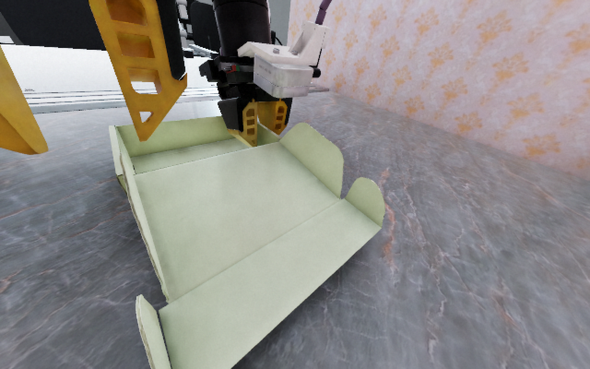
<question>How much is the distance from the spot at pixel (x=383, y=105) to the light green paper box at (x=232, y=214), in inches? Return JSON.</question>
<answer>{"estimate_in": 26.1}</answer>
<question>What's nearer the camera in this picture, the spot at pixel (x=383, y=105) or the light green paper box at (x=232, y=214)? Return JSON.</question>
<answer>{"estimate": "light green paper box at (x=232, y=214)"}</answer>
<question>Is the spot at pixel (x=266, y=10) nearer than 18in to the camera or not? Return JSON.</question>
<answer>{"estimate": true}</answer>
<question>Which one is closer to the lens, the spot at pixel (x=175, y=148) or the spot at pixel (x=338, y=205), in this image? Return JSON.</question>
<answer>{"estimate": "spot at pixel (x=338, y=205)"}</answer>
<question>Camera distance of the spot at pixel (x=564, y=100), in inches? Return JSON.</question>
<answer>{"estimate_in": 14.5}</answer>
